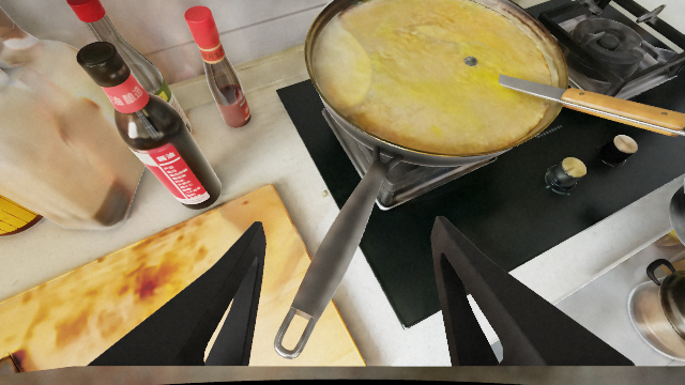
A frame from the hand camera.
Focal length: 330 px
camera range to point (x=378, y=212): 47.9 cm
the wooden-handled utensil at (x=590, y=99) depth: 34.4 cm
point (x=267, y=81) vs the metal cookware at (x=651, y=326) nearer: point (x=267, y=81)
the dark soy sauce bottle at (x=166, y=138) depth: 34.8 cm
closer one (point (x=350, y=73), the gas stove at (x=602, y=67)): point (x=350, y=73)
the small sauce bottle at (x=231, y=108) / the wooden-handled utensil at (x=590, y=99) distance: 47.0 cm
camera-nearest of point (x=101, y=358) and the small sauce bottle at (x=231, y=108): point (x=101, y=358)
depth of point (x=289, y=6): 52.1 cm
